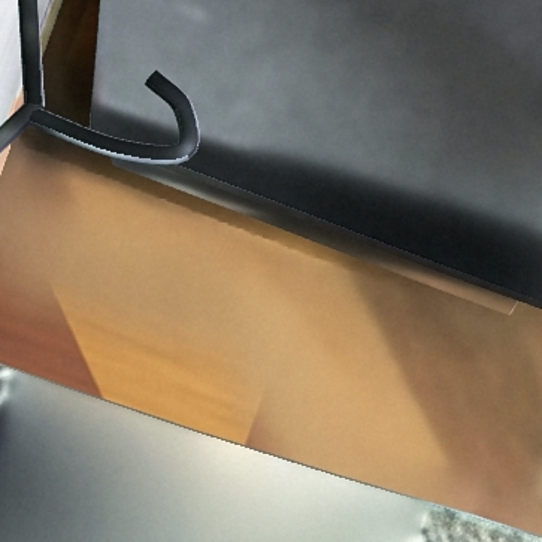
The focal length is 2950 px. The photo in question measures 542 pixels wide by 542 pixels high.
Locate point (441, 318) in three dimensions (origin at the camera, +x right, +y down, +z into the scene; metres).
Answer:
(0.129, 0.036, 2.228)

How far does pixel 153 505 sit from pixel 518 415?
1.822ft

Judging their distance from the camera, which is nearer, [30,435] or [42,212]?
[30,435]

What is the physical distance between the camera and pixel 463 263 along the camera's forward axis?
6.994 feet

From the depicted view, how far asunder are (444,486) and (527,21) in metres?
0.350

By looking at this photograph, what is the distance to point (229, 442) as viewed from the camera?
174.1 centimetres

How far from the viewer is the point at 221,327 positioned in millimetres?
2206

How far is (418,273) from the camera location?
7.265 feet

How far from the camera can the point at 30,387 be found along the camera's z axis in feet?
5.685

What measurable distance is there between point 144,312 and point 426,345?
0.214 meters

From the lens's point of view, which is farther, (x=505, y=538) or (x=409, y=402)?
(x=409, y=402)

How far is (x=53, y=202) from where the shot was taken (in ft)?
7.261

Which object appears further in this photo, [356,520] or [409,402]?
[409,402]

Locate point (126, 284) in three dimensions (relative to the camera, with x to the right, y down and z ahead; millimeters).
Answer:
(-108, 10, 2205)

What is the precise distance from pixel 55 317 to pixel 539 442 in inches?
14.75

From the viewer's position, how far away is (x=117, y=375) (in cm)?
218.8

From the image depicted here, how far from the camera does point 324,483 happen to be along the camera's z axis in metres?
1.739
